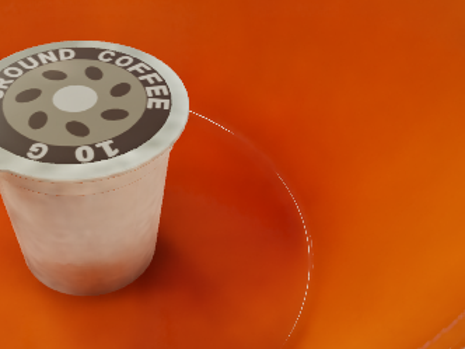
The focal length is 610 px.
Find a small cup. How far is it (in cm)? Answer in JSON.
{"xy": [74, 178], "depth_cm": 11.2}
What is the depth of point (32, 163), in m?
0.115
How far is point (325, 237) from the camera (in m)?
0.158
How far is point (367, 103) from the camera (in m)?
0.153
